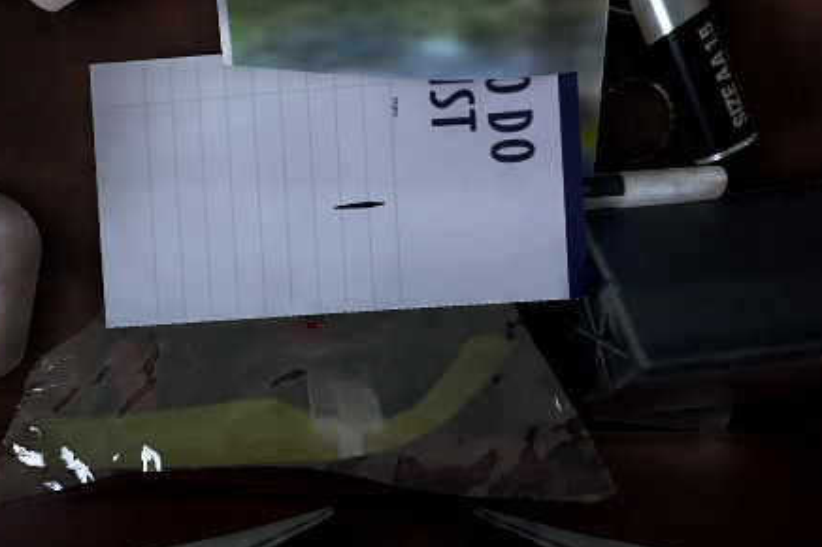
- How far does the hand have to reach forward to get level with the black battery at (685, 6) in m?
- 0.060 m.
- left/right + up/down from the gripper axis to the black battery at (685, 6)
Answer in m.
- 0.066 m to the right; 0.101 m up.
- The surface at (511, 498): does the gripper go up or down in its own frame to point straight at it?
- Down.
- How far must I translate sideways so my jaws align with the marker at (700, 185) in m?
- 0.079 m to the right.
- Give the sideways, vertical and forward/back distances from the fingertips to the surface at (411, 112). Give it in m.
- 0.002 m to the right; 0.078 m up; 0.062 m forward.
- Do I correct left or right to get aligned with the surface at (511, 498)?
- Right.
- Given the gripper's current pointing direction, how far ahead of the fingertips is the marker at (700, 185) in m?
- 0.056 m.
